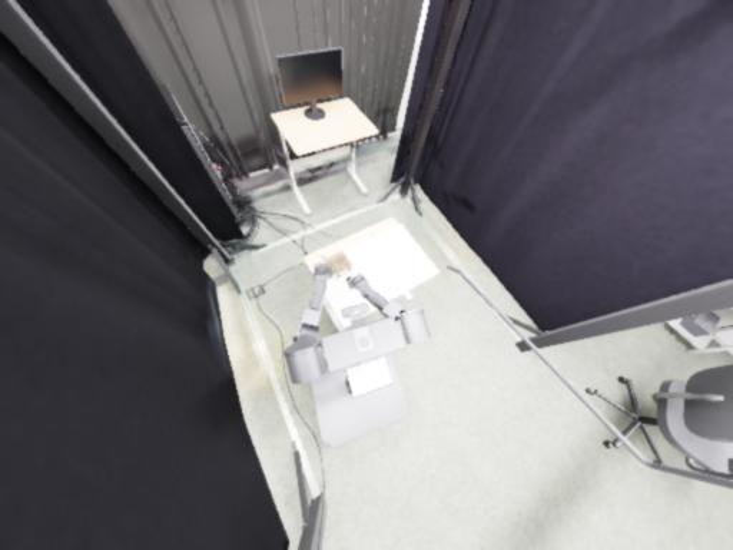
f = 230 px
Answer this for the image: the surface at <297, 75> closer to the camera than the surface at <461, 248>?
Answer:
yes
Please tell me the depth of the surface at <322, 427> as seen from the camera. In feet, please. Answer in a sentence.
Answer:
Judging by eye, the surface at <322, 427> is 4.8 ft from the camera.
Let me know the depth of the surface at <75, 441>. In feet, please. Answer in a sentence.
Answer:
The z-distance from the camera to the surface at <75, 441> is 1.6 ft.
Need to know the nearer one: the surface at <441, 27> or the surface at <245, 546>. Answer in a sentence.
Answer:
Between the surface at <441, 27> and the surface at <245, 546>, the one closer to the camera is the surface at <245, 546>.
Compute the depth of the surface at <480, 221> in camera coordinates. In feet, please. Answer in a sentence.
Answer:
From the lens, the surface at <480, 221> is about 6.9 ft away.
